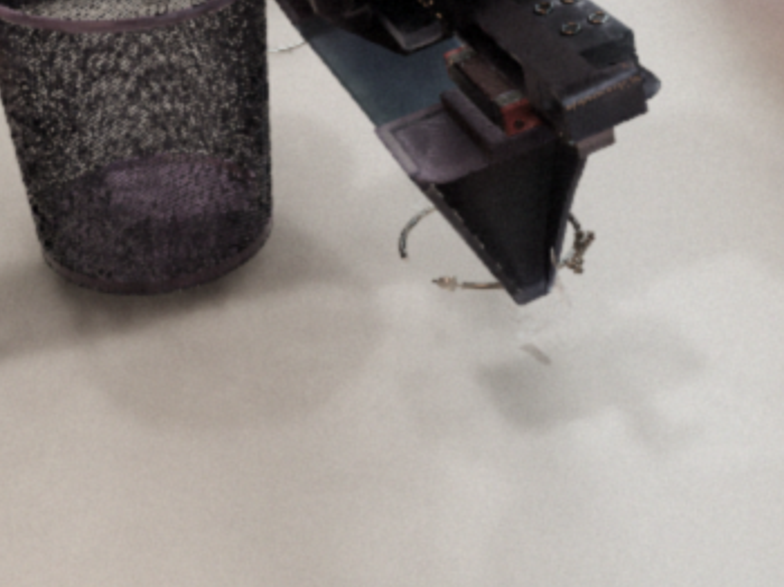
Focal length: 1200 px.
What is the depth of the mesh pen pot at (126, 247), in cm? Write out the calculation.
Actual size ≈ 8.0 cm
Edge pixels: (2, 105), (268, 100)
Apparent size = √((268 − 2)² + (105 − 100)²) = 266 px
Distance = focal length × actual size ÷ apparent size = 1200 × 8.0 ÷ 266 = 36.1 cm
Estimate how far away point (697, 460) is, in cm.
33.6
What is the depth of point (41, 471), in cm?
32.5
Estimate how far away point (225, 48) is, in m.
0.36
